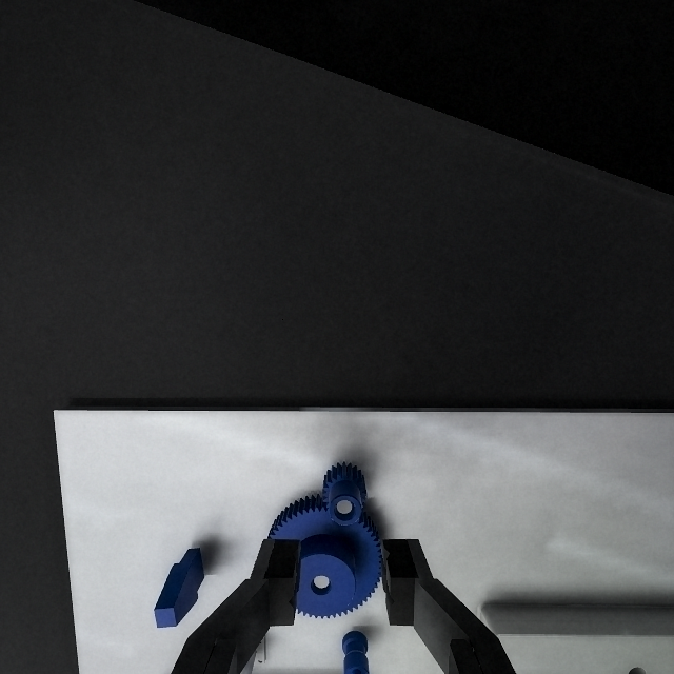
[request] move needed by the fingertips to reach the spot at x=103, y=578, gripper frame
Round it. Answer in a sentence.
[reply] Along the gripper's own axes, the spot at x=103, y=578 is offset from the fingertips by 13 cm left, 5 cm down and 3 cm forward.
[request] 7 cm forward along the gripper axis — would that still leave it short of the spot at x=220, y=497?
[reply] no
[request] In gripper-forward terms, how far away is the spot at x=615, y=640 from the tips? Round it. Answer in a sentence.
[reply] Along the gripper's pointing direction, the spot at x=615, y=640 lies ahead of the fingertips by 2 cm.
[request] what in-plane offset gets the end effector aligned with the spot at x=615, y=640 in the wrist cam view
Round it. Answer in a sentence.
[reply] To line the gripper up with the spot at x=615, y=640, it should move 14 cm right and 7 cm down.
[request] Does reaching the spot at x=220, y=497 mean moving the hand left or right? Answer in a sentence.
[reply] Compared with the jaws, the spot at x=220, y=497 is off to the left.
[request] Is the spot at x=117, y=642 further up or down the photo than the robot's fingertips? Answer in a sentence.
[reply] In the photo, the spot at x=117, y=642 appears further down.
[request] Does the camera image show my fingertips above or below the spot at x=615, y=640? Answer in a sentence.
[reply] The fingertips appear above the spot at x=615, y=640 in the camera image.
